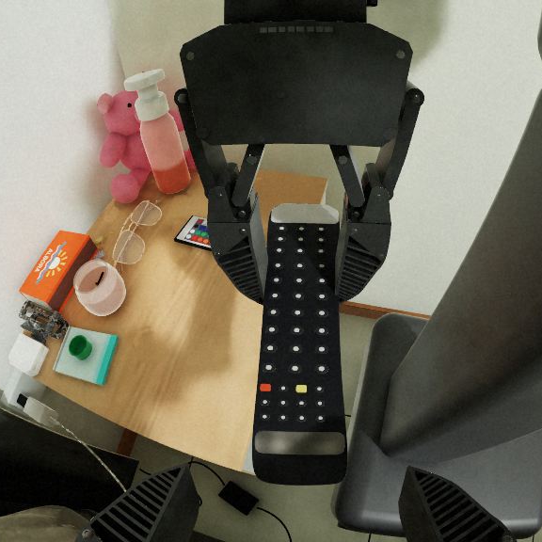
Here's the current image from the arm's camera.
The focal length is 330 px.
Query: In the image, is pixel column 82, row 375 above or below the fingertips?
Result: Above
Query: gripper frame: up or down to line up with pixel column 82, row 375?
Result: Down
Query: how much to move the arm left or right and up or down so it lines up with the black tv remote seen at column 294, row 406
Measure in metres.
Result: Left 0.003 m / up 0.004 m
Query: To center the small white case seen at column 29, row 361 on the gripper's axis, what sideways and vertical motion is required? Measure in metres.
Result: Left 0.370 m / down 0.091 m
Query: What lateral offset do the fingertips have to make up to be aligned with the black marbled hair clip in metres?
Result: Left 0.365 m
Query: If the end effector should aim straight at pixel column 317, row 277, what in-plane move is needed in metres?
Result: Right 0.010 m / up 0.054 m
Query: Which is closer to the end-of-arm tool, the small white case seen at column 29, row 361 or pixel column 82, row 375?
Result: Pixel column 82, row 375
